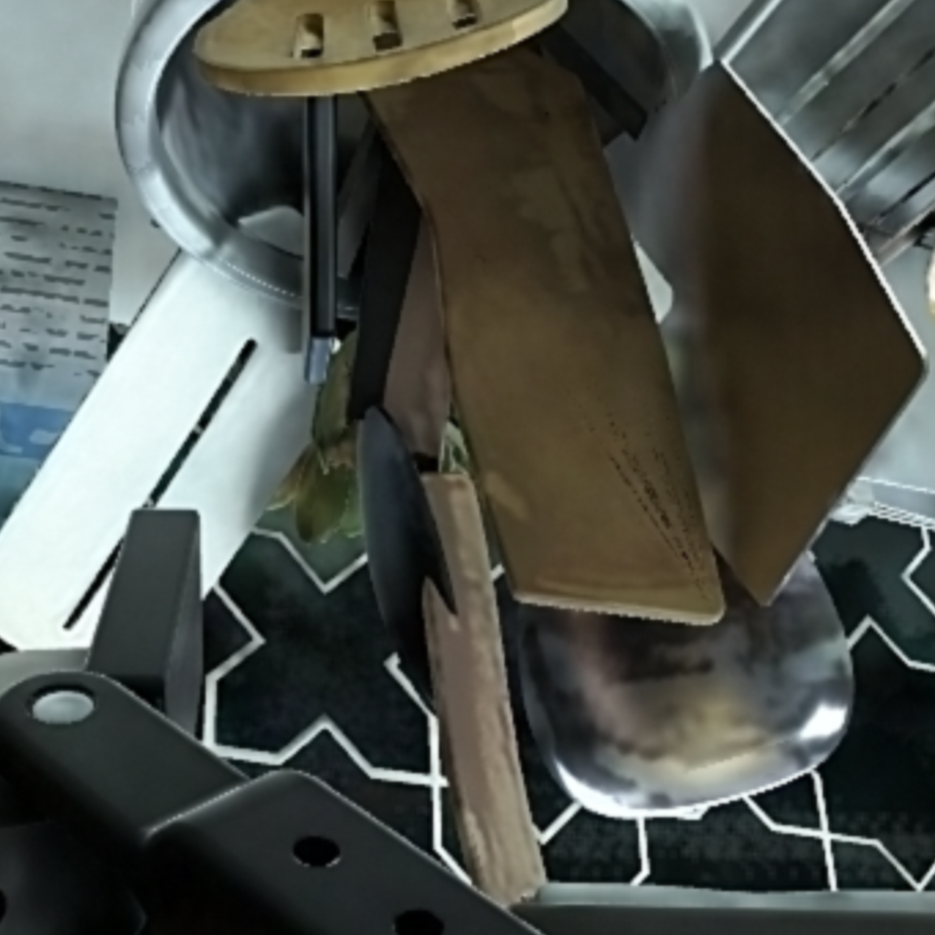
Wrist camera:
Report the horizontal and vertical correction that brings the gripper in line with the wooden spoon at 267,58. Give it in m. Roughly is fine. Digits only. Use signs: + is right and down.
[-0.04, -0.04]
Please estimate the fingertips' distance from the black utensil at 393,544. Give it in m. Roughly is fine. Digits only.
0.22
To get the tool pointing straight at the surface at 832,23, which way do I go and by how much? Give it in m. Roughly is fine. Digits only. Use signs: + is right and down.
[0.15, -0.01]
Looking at the image, how far left or right of the fingertips is the surface at 911,346? Give it in m. Roughly is fine. Digits only. Positive means right.
0.07
I need to know which of the surface at 223,319 and the wooden spatula is closer to the gripper fingertips.
wooden spatula
would 0.05 m of forward travel leave the gripper short of the wooden spoon at 267,58
Answer yes or no.
yes
